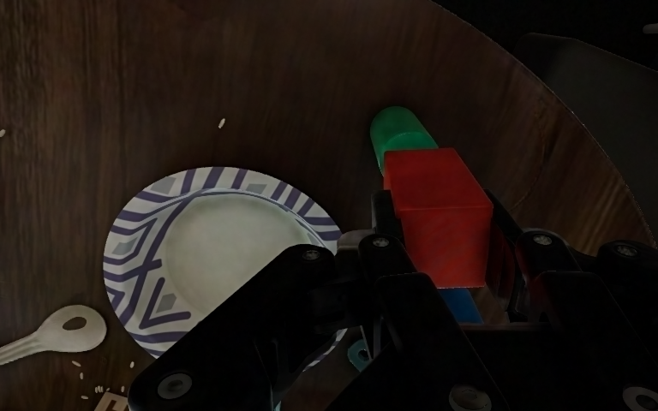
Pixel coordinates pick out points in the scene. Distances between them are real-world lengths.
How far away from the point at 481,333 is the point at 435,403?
0.091ft

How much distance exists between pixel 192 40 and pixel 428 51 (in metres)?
0.131

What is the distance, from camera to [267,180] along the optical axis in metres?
0.256

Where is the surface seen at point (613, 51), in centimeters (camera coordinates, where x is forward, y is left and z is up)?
(128.5, -77.3, 41.9)

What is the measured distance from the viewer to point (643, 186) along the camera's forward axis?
109.6 cm

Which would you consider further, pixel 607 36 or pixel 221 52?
pixel 607 36

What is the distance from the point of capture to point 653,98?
101.6cm

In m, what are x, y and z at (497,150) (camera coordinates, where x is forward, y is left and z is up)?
(0.282, -0.101, 0.033)

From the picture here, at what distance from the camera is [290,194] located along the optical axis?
0.258 meters

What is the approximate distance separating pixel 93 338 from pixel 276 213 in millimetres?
167

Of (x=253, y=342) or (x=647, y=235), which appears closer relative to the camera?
(x=253, y=342)

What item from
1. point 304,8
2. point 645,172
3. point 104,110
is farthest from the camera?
point 645,172

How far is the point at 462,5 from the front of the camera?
1.243 meters

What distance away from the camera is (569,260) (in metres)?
0.112

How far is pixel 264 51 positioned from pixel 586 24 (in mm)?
1293

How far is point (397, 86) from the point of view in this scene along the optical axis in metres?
0.268

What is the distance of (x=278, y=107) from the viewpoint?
0.899 ft
